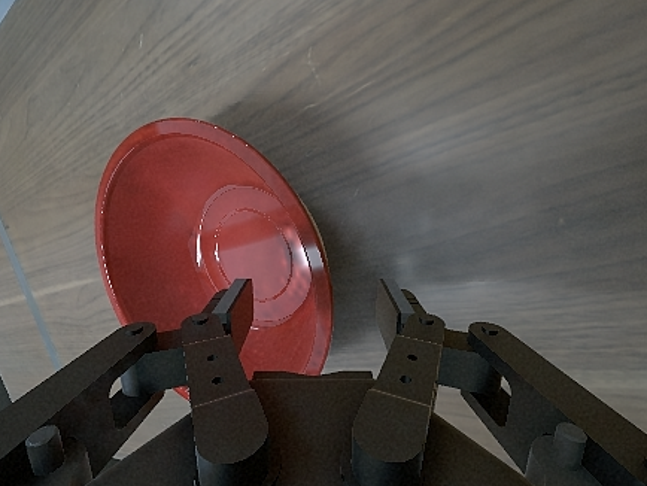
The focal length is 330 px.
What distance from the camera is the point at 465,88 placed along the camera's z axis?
0.144 meters

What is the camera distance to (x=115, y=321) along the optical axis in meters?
0.323

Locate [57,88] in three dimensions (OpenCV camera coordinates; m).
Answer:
(-0.222, -0.129, 0.274)

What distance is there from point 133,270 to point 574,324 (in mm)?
250

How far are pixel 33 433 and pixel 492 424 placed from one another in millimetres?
110

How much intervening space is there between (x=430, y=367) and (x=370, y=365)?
133mm

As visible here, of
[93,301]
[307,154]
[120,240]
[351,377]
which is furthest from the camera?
[93,301]

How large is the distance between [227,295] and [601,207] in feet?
0.508

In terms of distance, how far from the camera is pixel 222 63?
196 millimetres

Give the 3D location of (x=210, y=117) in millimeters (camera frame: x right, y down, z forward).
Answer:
(-72, -81, 210)

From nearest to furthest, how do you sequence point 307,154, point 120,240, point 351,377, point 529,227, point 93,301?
point 351,377 → point 529,227 → point 307,154 → point 120,240 → point 93,301

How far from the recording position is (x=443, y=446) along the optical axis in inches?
2.50

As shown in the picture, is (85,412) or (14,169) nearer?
(85,412)

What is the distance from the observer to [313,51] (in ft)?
0.558

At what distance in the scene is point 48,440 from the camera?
0.064 m

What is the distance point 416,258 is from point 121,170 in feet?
0.548

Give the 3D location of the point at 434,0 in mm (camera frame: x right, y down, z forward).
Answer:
(48, -105, 141)

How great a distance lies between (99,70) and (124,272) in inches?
6.15

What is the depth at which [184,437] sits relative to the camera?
0.214 ft

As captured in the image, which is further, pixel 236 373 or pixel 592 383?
pixel 592 383

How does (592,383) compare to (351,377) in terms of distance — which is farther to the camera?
(592,383)

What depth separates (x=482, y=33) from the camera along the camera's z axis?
0.136 metres

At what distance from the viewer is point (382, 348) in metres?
0.195
